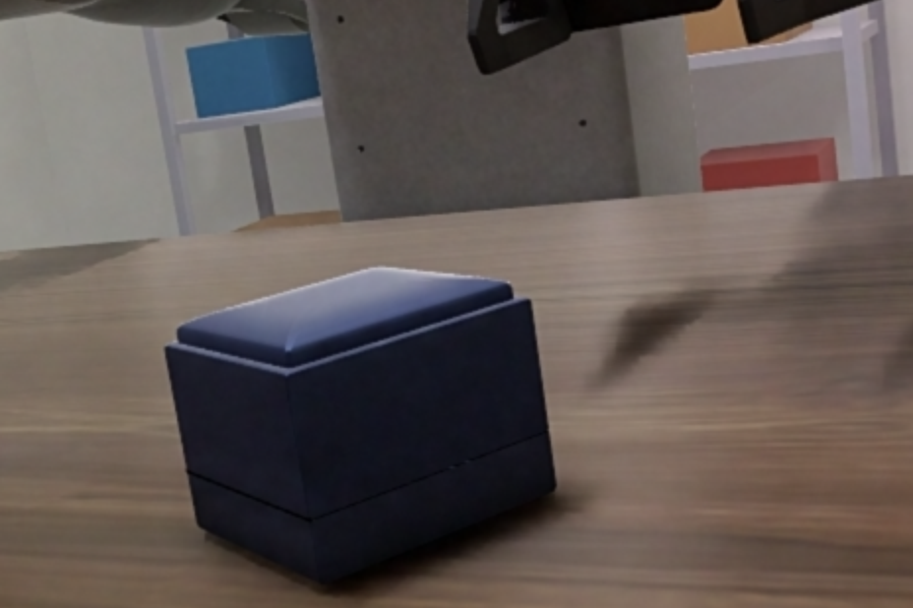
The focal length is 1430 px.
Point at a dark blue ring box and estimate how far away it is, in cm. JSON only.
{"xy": [309, 404], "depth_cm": 29.6}
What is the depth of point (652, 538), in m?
0.302
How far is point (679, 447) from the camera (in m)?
0.354
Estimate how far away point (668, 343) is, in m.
0.452
